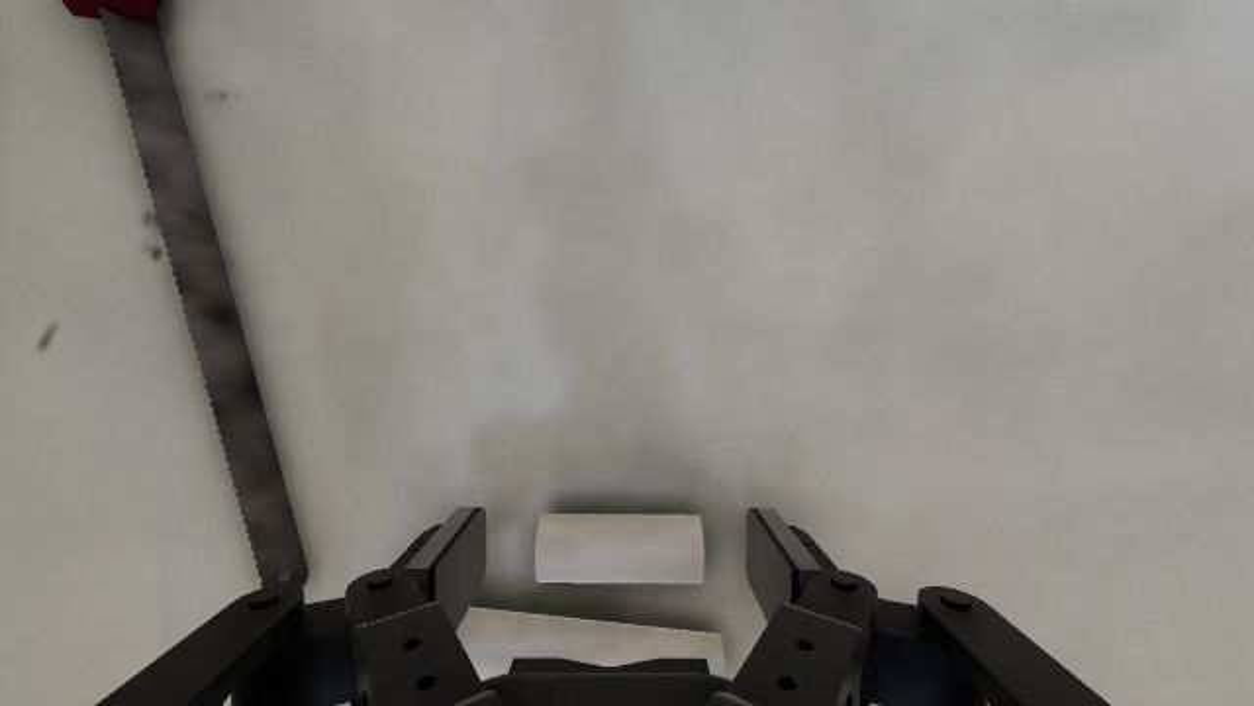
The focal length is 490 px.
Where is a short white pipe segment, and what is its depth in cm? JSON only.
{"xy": [602, 554], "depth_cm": 13.8}
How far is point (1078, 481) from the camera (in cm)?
15.5
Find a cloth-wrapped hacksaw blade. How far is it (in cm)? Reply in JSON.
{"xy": [249, 453], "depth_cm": 14.8}
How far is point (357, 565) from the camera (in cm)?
15.7
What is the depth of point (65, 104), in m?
0.15
